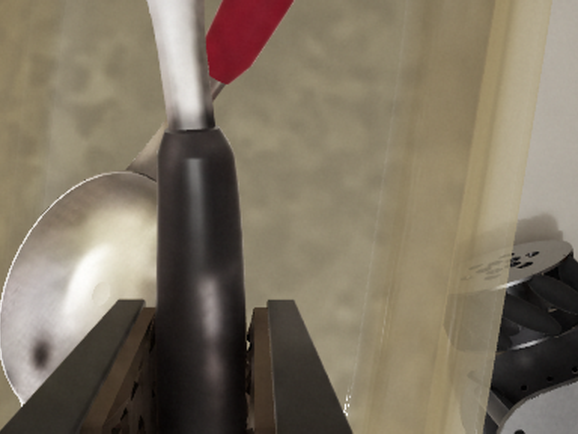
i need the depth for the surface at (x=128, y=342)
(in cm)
9.9
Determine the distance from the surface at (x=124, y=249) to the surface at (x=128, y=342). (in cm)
8.1
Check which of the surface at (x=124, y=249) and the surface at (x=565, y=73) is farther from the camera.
surface at (x=565, y=73)
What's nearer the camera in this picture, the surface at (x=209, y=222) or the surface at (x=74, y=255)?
surface at (x=209, y=222)
